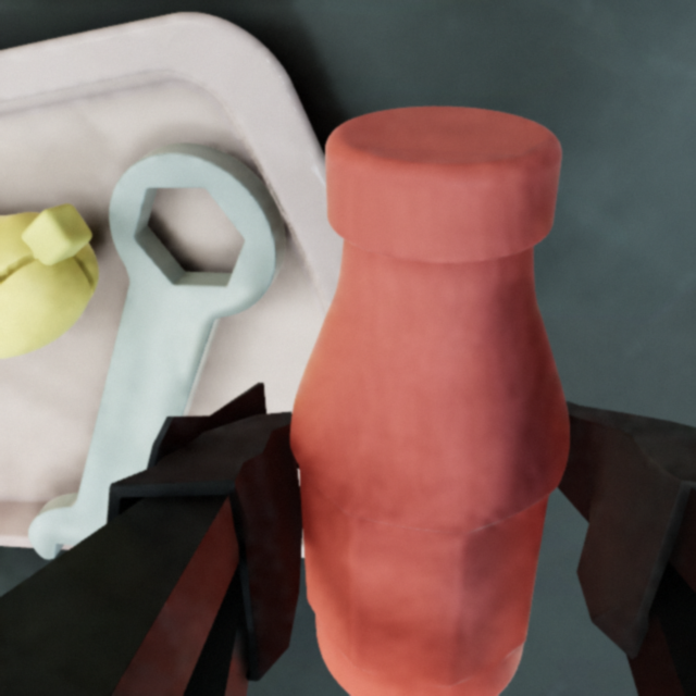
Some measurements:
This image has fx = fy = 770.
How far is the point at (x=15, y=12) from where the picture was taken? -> ~15.6 cm
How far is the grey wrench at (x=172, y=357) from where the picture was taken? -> ~18.6 cm
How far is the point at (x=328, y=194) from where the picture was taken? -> ~7.1 cm
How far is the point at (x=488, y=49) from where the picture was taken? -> ~13.8 cm
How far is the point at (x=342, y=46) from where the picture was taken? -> ~14.4 cm
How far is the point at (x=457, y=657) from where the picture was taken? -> ~8.6 cm
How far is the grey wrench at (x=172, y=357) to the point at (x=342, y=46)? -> ~8.3 cm
